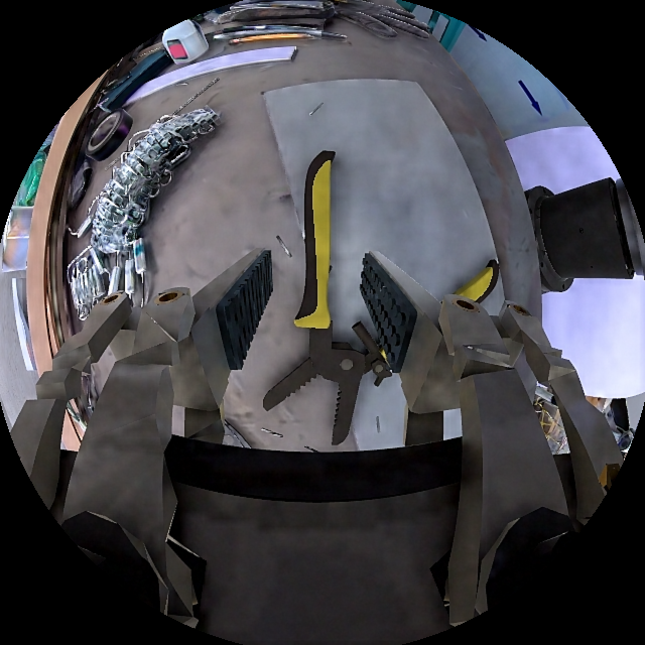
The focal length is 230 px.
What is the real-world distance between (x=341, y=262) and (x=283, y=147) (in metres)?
0.09

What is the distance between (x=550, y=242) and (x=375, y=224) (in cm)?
21.0

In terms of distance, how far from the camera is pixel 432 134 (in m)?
0.12

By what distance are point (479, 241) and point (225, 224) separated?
0.579 feet

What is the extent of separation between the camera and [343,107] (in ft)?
0.38

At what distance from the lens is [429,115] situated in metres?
0.12

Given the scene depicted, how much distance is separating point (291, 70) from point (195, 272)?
0.653 ft

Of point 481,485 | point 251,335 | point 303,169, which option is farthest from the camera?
point 303,169

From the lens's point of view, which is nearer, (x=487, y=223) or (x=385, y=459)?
(x=385, y=459)

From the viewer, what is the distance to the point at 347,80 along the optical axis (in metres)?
0.11

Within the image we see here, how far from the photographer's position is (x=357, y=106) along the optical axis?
0.12 meters

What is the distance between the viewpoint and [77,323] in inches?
5.09

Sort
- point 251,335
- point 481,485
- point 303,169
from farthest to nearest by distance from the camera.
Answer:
point 303,169, point 251,335, point 481,485

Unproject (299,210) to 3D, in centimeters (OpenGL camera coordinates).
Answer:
(-1.4, 6.8, -12.6)

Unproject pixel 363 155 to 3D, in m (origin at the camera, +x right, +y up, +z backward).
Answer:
(0.027, 0.111, -0.122)

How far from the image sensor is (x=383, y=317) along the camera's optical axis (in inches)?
2.57

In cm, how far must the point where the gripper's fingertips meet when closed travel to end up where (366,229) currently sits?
5.4

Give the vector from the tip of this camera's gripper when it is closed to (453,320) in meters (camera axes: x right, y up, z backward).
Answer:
(0.025, -0.022, 0.064)

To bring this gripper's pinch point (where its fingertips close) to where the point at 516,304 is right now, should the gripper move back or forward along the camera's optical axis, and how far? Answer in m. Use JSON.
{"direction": "back", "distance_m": 0.057}

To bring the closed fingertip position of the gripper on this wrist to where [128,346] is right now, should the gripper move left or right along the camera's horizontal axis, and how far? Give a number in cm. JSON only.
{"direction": "left", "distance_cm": 3.9}

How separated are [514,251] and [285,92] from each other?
22.6 centimetres

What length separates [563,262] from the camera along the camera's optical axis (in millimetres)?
138

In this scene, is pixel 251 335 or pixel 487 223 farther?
pixel 487 223

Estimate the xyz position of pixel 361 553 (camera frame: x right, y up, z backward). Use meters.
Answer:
(0.003, -0.018, -0.011)

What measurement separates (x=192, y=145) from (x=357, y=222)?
0.14 meters

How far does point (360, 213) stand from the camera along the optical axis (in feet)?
0.42
